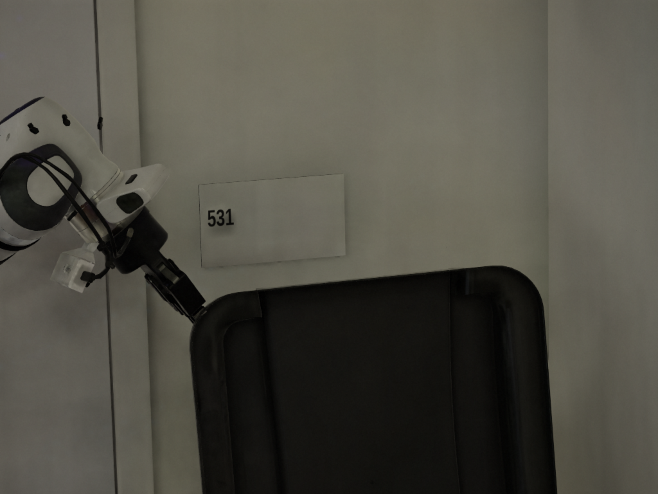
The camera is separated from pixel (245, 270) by 3.09 m.
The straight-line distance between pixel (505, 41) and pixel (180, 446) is 0.72 m.
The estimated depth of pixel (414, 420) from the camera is 2.81 m.
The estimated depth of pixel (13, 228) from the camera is 2.57 m.
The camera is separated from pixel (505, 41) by 3.15 m.
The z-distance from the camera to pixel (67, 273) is 2.62 m.
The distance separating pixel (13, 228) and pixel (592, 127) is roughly 0.87 m.
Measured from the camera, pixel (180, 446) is 3.12 m away.
